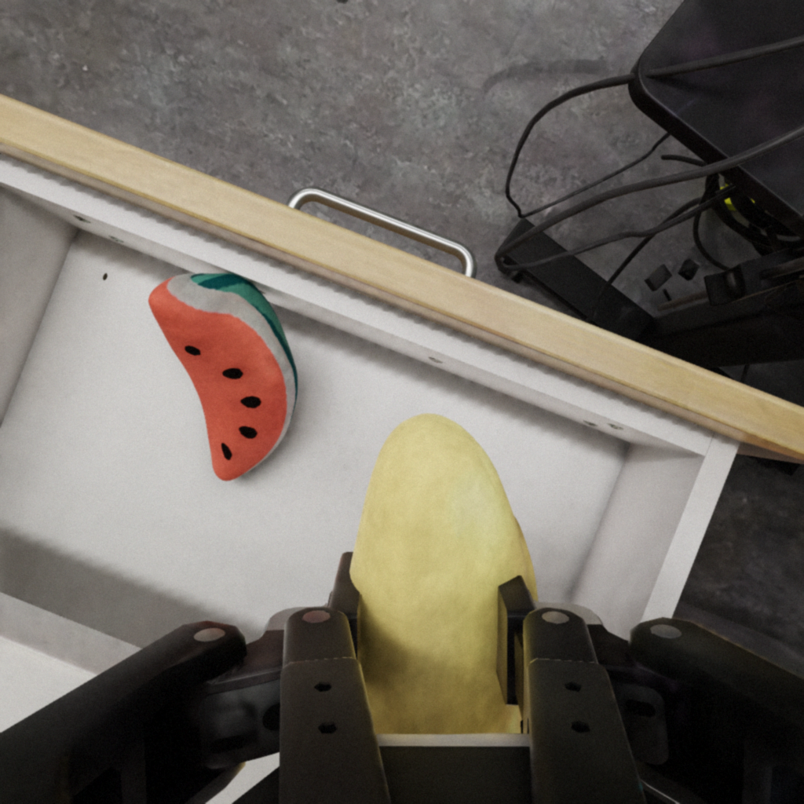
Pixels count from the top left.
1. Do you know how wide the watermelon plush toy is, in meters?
0.052 m.
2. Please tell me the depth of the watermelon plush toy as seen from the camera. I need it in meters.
0.283 m.
